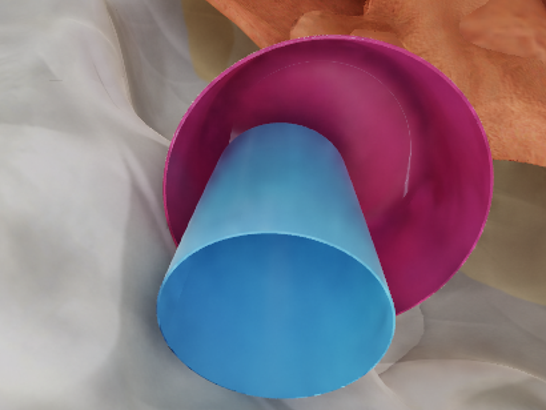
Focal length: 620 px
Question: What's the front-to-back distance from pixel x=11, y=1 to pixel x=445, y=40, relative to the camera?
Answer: Looks like 6.0 cm.

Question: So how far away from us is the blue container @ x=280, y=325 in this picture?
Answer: Somewhere near 24.7 cm.

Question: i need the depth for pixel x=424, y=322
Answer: Close to 41.7 cm.

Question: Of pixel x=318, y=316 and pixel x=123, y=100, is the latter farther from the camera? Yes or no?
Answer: yes

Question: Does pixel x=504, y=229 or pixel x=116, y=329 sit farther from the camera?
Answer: Looks like pixel x=504, y=229.

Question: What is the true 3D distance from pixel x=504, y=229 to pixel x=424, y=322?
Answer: 11.9 cm

